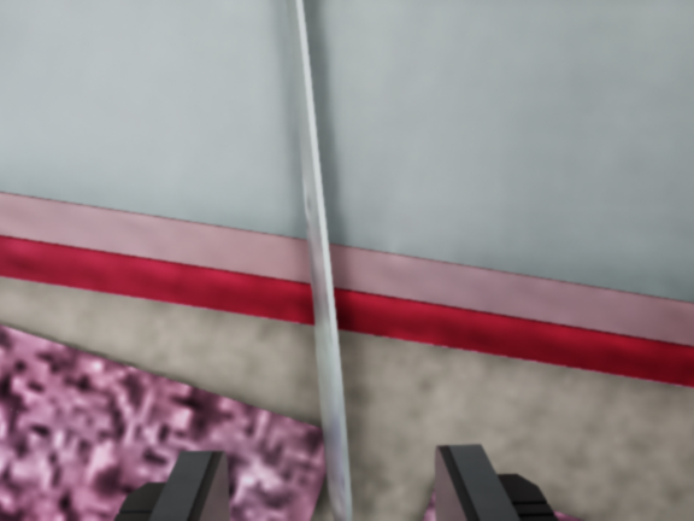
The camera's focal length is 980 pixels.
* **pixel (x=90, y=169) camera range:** 0.193 m
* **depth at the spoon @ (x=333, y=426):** 0.193 m
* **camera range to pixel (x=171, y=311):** 0.200 m
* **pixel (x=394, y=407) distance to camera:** 0.204 m
